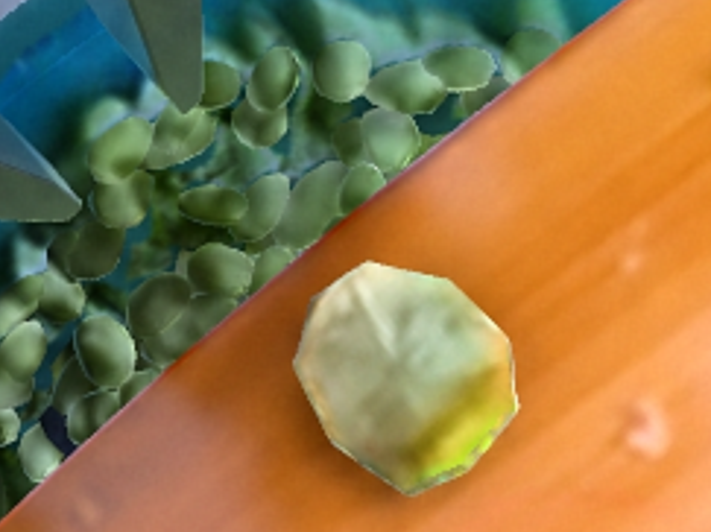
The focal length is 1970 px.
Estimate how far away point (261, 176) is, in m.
0.38
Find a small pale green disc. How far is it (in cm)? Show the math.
Pixel: (393, 375)
Endpoints: (333, 441), (473, 301)
Size in pixels = √((473 − 333)² + (441 − 301)²) = 198 px
Real size ≈ 2.3 cm
Distance = focal length × real size ÷ size in pixels = 1970 × 2.3 ÷ 198 = 22.9 cm
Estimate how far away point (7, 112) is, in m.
0.36
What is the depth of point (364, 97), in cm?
37.3
